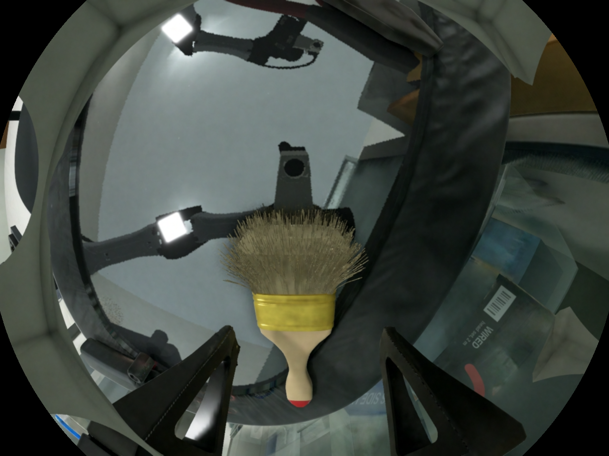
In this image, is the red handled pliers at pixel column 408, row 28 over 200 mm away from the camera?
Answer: no
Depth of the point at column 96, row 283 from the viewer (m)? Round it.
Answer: Depth: 0.14 m.
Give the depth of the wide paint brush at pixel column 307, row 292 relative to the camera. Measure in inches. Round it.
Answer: Around 5 in.
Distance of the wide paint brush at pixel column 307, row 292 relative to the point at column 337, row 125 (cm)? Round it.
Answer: ~9 cm
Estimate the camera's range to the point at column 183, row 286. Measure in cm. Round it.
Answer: It's about 14 cm away.
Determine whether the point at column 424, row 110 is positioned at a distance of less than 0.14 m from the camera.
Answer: yes
